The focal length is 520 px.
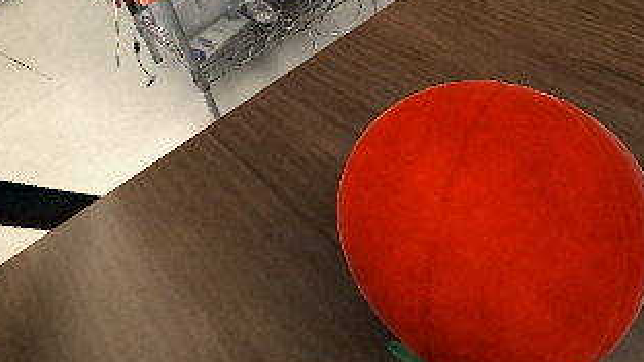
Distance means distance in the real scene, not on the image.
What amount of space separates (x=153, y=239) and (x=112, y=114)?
1392 millimetres

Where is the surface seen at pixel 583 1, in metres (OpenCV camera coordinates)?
(0.082, -0.058, 0.175)

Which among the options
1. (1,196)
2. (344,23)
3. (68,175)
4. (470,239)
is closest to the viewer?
(470,239)

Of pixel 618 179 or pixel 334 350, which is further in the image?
pixel 334 350

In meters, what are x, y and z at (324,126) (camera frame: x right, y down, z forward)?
(0.000, -0.017, 0.160)

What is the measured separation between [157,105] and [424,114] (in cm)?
140.1

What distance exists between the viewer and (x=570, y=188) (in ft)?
0.242

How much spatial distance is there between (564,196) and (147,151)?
129.4 centimetres

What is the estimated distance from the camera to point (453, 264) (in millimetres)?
75

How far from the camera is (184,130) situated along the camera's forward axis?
4.257 feet

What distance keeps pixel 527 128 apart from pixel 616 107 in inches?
3.22

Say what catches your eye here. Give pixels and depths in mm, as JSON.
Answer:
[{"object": "red tomato toy", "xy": [449, 210], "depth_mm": 76}]

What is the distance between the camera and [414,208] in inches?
3.09

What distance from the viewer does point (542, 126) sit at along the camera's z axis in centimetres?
7.8

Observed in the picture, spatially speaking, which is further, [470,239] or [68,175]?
[68,175]

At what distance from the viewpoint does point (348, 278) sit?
0.125 meters

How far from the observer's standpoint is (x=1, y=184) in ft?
0.448

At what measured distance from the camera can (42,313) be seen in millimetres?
133
